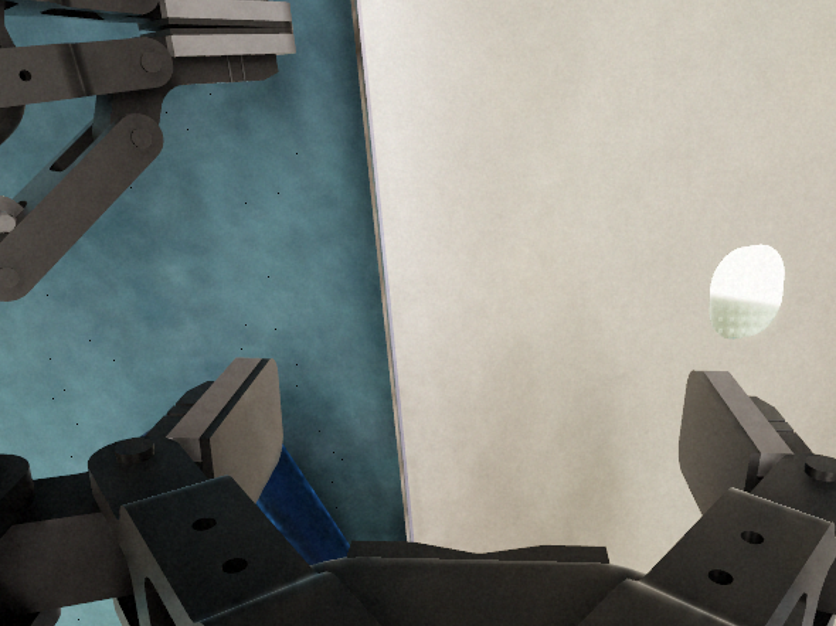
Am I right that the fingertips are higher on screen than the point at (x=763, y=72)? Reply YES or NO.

NO

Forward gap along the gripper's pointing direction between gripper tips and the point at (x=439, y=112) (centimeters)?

Approximately 4.2 cm

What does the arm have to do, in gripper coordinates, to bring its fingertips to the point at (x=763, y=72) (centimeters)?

Right 7.7 cm; up 6.3 cm; forward 7.9 cm

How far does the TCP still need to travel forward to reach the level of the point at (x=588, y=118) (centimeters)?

Approximately 5.8 cm

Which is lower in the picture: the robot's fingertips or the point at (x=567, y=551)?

The point at (x=567, y=551)

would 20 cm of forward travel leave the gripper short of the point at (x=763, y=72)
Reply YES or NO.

NO

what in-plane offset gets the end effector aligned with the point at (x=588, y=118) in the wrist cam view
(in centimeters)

Right 2.7 cm; up 5.2 cm

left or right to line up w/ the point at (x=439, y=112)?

Left

